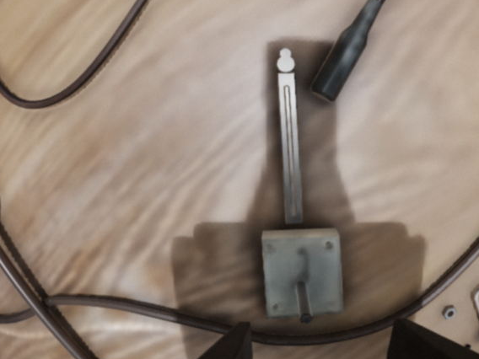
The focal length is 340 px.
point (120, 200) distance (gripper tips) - 0.098 metres.
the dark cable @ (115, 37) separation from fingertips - 0.127 metres.
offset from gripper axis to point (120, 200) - Left: 0.077 metres, up: 0.021 metres.
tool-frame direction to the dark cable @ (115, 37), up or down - Up.
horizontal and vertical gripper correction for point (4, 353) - Left: 0.191 metres, down: 0.076 metres.
